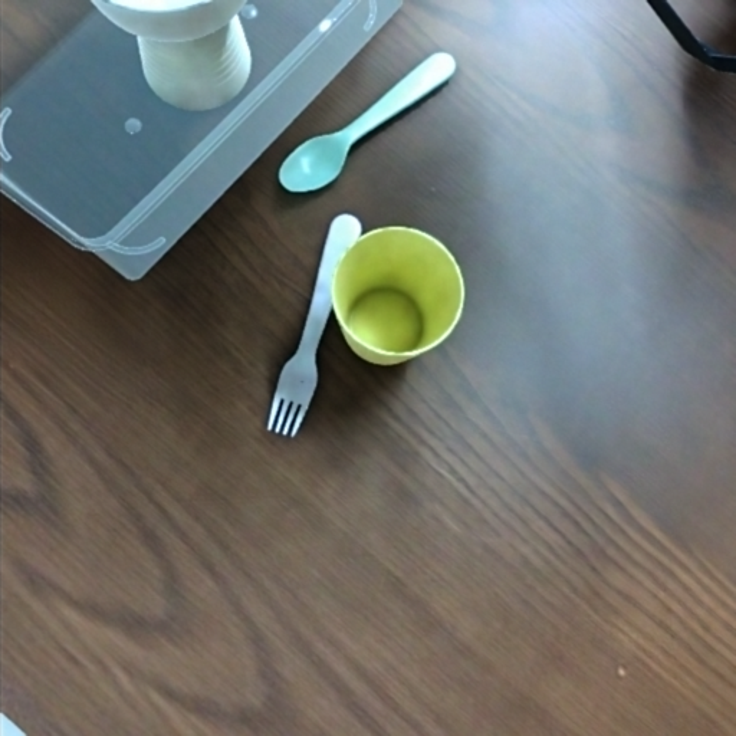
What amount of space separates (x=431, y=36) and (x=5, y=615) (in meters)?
0.491

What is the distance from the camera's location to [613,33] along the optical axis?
563mm

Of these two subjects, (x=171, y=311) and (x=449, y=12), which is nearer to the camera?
(x=171, y=311)

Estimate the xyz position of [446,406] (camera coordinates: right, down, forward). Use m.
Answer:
(0.053, 0.026, 0.502)

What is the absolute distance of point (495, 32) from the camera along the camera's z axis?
556mm

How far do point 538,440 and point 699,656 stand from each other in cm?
17.2

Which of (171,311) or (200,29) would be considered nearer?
(200,29)

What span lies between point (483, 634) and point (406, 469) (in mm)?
116

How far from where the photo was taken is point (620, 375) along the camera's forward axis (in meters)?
0.515

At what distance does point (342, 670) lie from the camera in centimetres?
46.7

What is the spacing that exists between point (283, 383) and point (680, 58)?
1.273ft

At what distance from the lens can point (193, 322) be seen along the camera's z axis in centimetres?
50.0

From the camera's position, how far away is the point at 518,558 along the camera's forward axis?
487 millimetres

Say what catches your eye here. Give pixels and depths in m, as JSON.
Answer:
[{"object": "white fork", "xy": [295, 371], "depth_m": 0.495}, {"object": "yellow cup", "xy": [380, 279], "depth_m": 0.498}, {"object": "mint green spoon", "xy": [318, 163], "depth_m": 0.524}]

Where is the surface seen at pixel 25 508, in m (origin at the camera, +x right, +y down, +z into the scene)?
(-0.217, 0.089, 0.471)

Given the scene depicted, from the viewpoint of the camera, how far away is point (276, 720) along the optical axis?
0.459 m

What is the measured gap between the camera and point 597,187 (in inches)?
21.23

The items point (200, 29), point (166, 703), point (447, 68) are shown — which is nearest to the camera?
point (200, 29)
